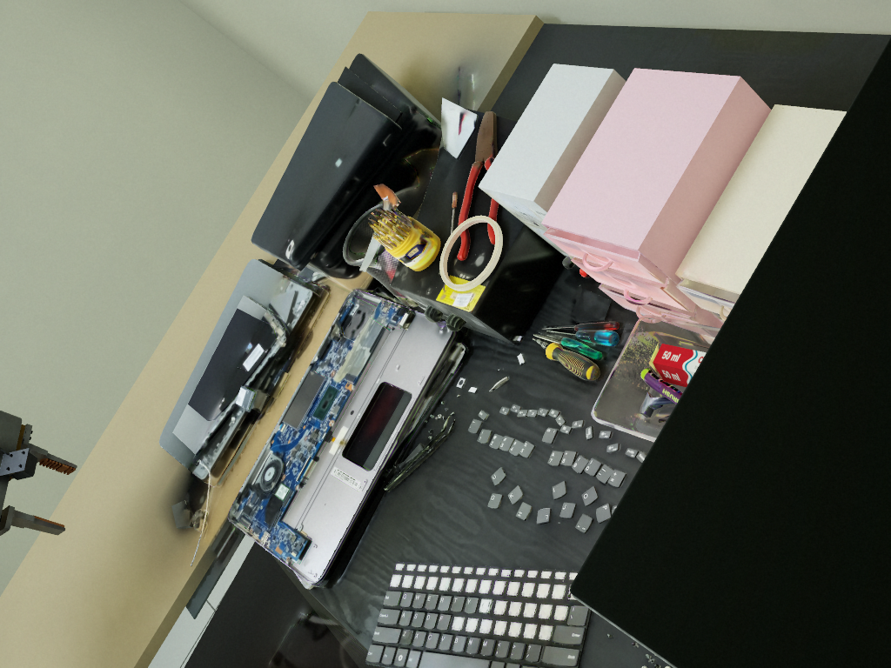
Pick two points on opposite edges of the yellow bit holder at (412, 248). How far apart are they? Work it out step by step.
Actual span ≈ 4.9 cm
Edge pixels: (395, 258), (420, 223)
Span in the image = sqrt((420 - 395)^2 + (258 - 223)^2) = 43 px
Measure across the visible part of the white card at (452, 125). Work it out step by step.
Actual span ≈ 5.4 cm
Edge pixels: (443, 145), (461, 107)
Span in the image = sqrt((461 - 443)^2 + (145 - 107)^2) = 42 px
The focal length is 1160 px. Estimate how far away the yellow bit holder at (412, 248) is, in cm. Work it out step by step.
Distance = focal length * actual span / span in the image = 1160 * 4.9 / 43 = 132.2 cm
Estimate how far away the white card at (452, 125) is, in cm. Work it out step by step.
Distance = focal length * actual span / span in the image = 1160 * 5.4 / 42 = 149.1 cm
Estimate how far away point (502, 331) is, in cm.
123.8
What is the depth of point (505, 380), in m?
1.23
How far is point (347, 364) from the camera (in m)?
1.41
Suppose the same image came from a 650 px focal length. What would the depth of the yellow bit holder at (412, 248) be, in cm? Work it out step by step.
Distance = focal length * actual span / span in the image = 650 * 4.9 / 43 = 74.1 cm
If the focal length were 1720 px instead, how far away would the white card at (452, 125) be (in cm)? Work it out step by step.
Distance = focal length * actual span / span in the image = 1720 * 5.4 / 42 = 221.1 cm
